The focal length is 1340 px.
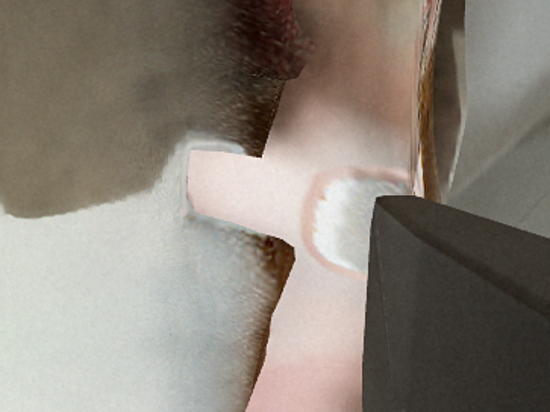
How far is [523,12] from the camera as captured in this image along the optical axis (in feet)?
0.83

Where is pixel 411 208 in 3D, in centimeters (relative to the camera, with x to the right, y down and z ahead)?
(0.7, 0.0, 7.0)

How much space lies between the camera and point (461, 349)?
2.11 inches

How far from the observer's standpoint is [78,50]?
0.259 ft

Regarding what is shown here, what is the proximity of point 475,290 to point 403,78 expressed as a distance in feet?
0.13

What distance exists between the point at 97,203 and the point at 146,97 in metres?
0.01

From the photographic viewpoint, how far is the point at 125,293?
11.1 centimetres

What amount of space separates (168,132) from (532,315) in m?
0.06

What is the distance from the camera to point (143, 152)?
0.302 ft

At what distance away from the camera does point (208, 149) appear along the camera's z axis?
0.335 feet

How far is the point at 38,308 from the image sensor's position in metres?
0.11

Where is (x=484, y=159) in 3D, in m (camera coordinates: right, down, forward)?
(0.044, -0.010, 0.283)

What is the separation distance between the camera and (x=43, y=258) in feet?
0.33

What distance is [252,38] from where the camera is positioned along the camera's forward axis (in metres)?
0.08

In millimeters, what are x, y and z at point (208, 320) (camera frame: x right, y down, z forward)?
(-6, 10, 118)
